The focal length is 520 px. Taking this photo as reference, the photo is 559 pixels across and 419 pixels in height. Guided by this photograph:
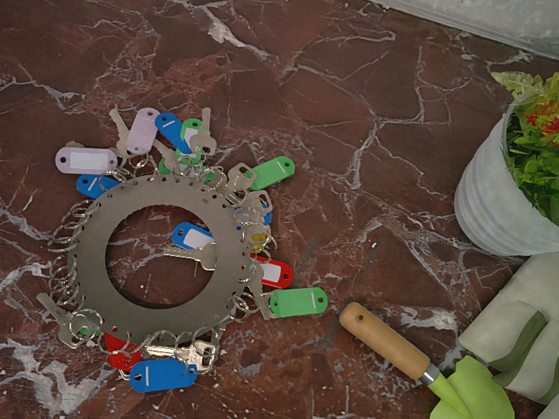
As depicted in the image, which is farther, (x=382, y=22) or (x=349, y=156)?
(x=382, y=22)

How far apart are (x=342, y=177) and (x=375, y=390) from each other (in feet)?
0.611

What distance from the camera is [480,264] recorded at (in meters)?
0.477

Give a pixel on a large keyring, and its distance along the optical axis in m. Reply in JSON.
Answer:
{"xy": [241, 272], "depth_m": 0.422}

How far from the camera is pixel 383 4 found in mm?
570

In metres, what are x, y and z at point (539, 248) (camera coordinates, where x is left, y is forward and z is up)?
(-0.209, 0.418, -0.031)

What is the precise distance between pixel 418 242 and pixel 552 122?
6.25 inches

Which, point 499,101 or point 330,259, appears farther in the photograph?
point 499,101

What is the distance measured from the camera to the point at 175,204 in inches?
17.06

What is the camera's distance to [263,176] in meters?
0.463

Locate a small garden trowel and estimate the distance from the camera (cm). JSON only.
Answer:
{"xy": [459, 411], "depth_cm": 40.9}

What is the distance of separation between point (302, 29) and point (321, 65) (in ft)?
0.149

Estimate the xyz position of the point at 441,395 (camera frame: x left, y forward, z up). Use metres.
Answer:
(-0.126, 0.408, -0.145)

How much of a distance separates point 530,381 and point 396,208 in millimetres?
179

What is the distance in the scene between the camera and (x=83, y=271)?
40.2cm

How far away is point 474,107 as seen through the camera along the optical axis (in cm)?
54.2

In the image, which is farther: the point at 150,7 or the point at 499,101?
the point at 499,101

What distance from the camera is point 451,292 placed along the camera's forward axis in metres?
0.461

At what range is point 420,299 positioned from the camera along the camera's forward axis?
0.453 metres
